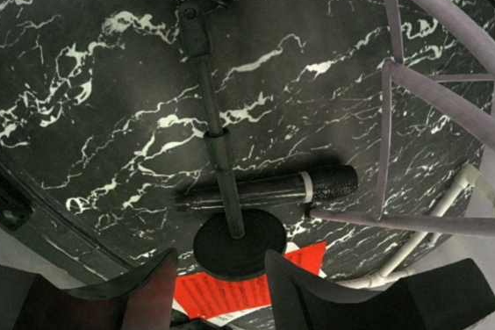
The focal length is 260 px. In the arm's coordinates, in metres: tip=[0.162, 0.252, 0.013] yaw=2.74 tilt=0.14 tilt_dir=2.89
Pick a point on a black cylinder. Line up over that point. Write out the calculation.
Black cylinder: at (312, 183)
Spot straight below the gripper: (204, 142)
Offset right in the image ~ 0.120 m
Offset up in the image ~ -0.070 m
Image right, in the arm's axes = (cos(yaw), sin(yaw)) = (cos(2.74), sin(2.74)) = (-0.920, 0.391)
Image up, in the arm's axes = (-sin(yaw), cos(yaw)) = (-0.391, -0.920)
Move = offset right * image right + offset up * image up = 0.120 * (-0.920, 0.391) + (-0.070) * (-0.391, -0.920) = (-0.083, 0.111) m
Goal = tip + move = (0.162, 0.252) + (-0.083, 0.111) = (0.079, 0.363) m
Length of the move = sqrt((-0.083)**2 + 0.111**2) = 0.139 m
Already lined up (within 0.02 m)? 0.139 >= 0.02, so no
